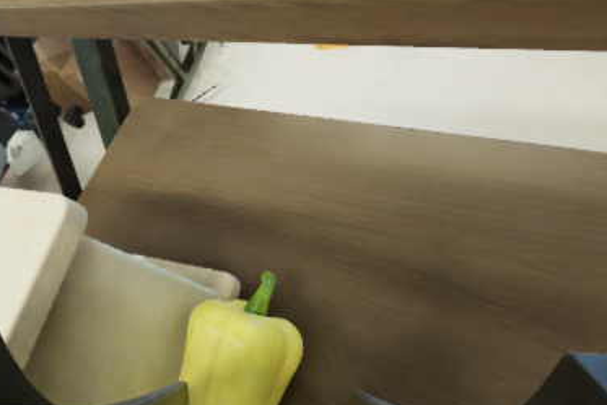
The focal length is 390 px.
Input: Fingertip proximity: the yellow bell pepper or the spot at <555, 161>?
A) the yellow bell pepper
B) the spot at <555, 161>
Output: A
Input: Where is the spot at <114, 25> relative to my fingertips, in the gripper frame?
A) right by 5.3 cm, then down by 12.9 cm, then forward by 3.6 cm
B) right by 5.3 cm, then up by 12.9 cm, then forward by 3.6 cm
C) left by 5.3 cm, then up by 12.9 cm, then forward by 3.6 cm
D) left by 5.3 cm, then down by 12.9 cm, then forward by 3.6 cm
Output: C
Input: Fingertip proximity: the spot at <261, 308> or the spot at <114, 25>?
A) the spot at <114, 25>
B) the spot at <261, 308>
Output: B
